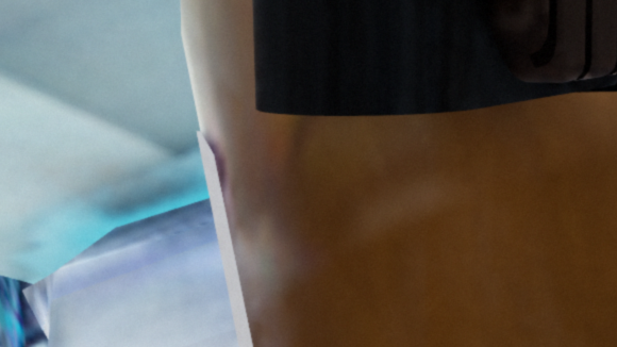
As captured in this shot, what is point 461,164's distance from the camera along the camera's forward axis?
0.10 m

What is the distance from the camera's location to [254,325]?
0.381 feet

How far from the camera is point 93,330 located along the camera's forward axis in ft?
0.94

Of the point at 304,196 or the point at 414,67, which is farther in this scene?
the point at 304,196

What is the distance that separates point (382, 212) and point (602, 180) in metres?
0.02

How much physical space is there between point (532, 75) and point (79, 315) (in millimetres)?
250

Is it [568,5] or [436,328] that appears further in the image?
[436,328]

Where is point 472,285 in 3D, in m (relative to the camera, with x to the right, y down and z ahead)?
(0.014, 0.009, 0.095)

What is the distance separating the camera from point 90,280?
0.29 metres

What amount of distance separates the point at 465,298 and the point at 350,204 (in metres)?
0.01

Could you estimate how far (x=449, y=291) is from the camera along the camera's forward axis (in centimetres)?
9.6

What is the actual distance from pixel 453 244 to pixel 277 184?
2.2 centimetres

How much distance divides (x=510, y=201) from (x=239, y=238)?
0.03 metres

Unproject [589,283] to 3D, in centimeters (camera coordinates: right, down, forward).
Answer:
(2.3, 0.9, 9.2)

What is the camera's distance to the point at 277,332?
111 millimetres

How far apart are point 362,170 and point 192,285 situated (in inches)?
7.03

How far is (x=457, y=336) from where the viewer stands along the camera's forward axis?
0.10m

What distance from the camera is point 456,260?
97 millimetres

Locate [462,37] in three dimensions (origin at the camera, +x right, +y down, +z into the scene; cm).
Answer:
(0.7, -0.6, 5.0)

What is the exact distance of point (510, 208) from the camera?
9.7cm
